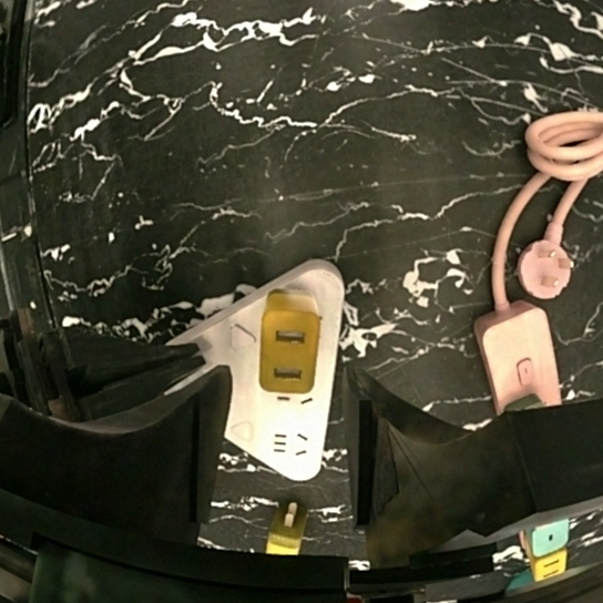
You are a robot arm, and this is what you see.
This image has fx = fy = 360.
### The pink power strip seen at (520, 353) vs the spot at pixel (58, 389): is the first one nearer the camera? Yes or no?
no

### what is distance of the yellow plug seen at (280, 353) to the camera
It's 15.8 centimeters away.

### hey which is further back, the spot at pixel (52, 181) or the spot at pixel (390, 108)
That's the spot at pixel (52, 181).

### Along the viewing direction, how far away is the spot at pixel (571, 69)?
I'd estimate 15.9 centimeters.

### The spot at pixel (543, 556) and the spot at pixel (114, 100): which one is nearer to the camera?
Pretty sure it's the spot at pixel (543, 556).

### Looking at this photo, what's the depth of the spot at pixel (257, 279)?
It's about 23.8 centimeters away.

